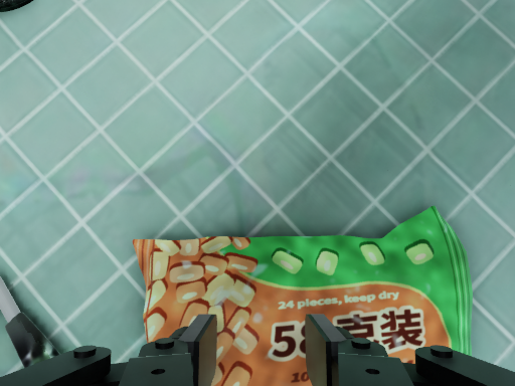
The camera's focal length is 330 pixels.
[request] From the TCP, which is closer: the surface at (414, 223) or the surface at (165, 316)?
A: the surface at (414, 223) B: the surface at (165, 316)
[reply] B: the surface at (165, 316)
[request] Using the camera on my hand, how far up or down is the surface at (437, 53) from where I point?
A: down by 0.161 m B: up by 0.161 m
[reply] B: up by 0.161 m
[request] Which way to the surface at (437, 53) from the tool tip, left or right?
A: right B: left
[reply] A: right
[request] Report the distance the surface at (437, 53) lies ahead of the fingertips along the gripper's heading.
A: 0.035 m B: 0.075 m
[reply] B: 0.075 m
